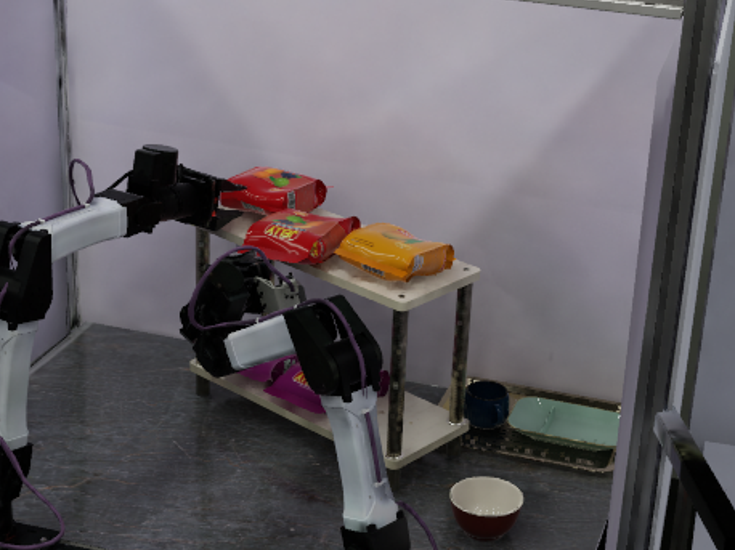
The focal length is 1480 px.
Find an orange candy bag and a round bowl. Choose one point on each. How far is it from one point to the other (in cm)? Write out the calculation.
Orange candy bag: pixel (398, 257), depth ≈ 230.5 cm
Round bowl: pixel (479, 509), depth ≈ 237.2 cm
Offset across the image ≈ 42.2 cm
Depth offset = 237.2 − 230.5 = 6.7 cm
Total distance = √(offset across the image² + depth offset²) = √(42.2² + 6.7²) = 42.7 cm
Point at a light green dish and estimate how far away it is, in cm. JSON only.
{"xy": [556, 430], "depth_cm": 264.0}
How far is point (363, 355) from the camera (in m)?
1.987
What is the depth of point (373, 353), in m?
1.999
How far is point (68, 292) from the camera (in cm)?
293.9
